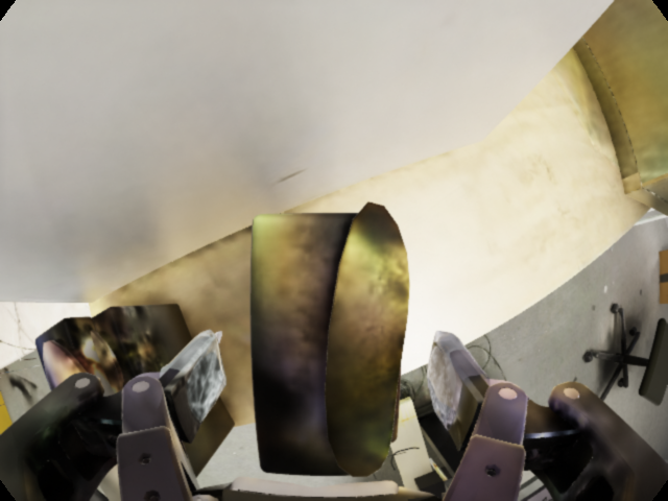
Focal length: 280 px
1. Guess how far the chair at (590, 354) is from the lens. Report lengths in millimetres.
Approximately 1048 millimetres
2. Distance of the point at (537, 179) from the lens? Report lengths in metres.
Approximately 0.256 metres
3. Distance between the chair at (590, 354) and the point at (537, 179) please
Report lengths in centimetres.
Approximately 162.7 centimetres
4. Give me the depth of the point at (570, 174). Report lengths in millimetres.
Approximately 259 millimetres
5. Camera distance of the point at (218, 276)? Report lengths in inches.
Approximately 9.3 inches
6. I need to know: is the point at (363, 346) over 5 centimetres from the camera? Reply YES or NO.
YES
